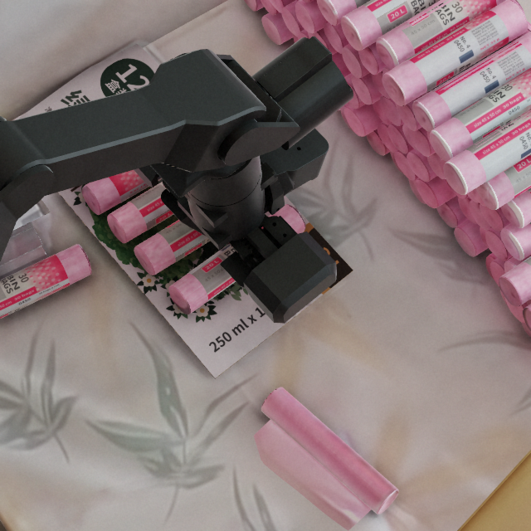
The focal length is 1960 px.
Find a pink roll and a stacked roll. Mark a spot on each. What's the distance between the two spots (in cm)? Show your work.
Pink roll: pixel (52, 275), depth ≈ 154.6 cm
Stacked roll: pixel (426, 77), depth ≈ 147.9 cm
Offset across the image ≈ 32.6 cm
Depth offset = 154.6 - 147.9 = 6.7 cm
Straight-line distance = √(offset across the image² + depth offset²) = √(32.6² + 6.7²) = 33.3 cm
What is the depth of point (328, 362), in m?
1.545
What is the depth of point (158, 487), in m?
1.494
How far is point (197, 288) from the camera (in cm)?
153.4
